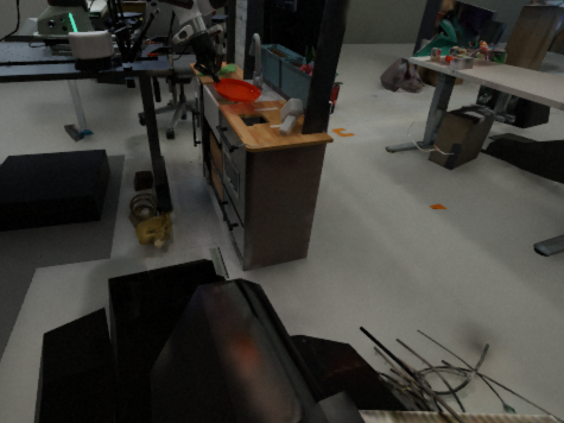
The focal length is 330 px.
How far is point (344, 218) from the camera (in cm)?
165.8
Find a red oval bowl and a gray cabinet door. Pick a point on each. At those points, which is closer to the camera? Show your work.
Red oval bowl: at (245, 89), depth ≈ 130.9 cm
Gray cabinet door: at (196, 113), depth ≈ 167.7 cm
Compare the depths: 130.9 < 167.7
Closer to the camera: red oval bowl
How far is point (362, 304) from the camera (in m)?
1.218
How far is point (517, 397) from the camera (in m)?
0.960
